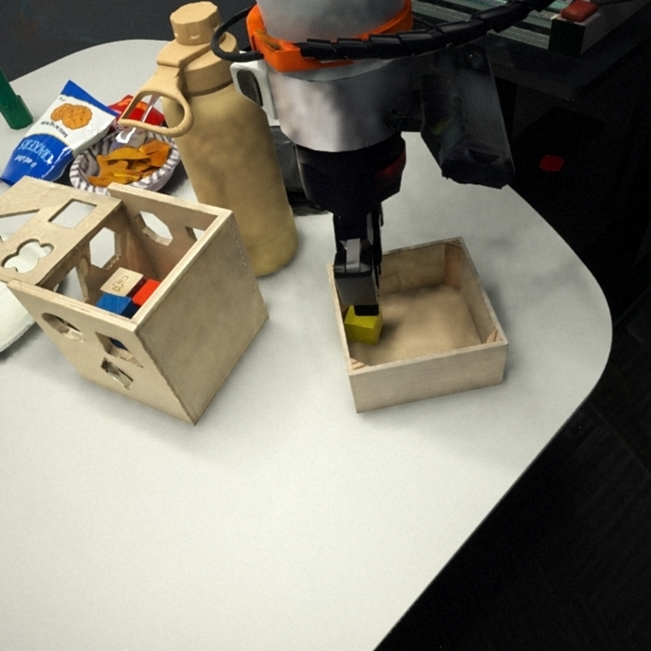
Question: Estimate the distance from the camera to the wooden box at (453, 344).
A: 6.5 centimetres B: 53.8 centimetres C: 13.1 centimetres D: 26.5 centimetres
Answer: B

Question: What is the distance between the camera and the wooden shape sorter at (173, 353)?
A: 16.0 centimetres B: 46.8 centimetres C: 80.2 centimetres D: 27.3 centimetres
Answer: B

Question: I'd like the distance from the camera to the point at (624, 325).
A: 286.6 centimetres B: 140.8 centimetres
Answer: B

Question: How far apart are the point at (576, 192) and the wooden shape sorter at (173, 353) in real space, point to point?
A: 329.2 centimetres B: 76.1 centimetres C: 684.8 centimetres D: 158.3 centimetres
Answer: D

